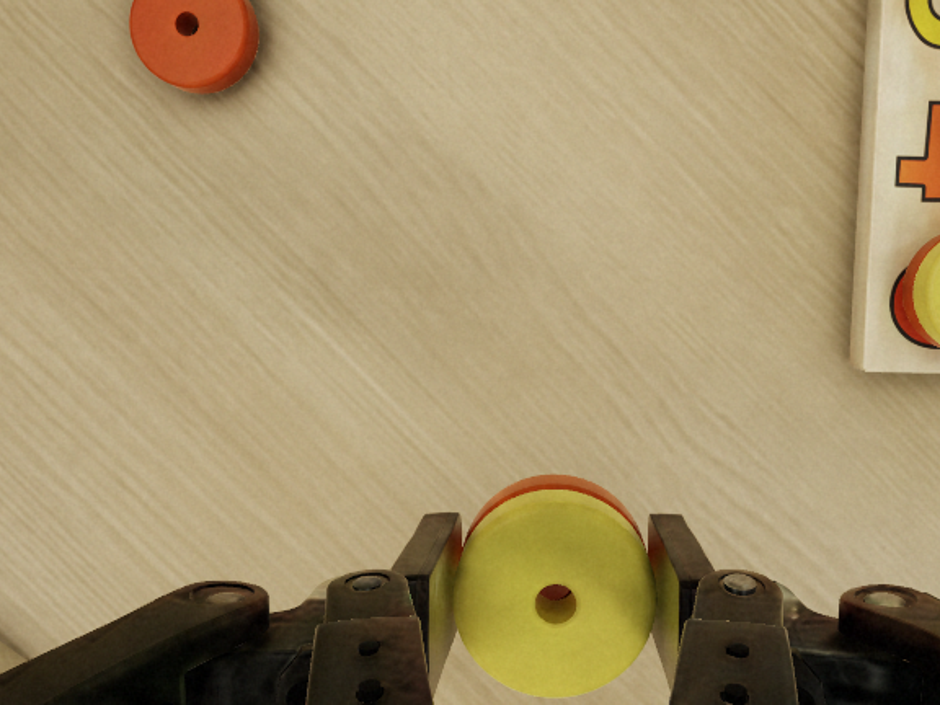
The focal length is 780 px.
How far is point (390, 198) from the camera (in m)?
0.252
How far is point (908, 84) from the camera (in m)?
0.232
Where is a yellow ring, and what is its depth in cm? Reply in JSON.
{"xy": [493, 557], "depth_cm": 13.7}
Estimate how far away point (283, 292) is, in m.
0.255
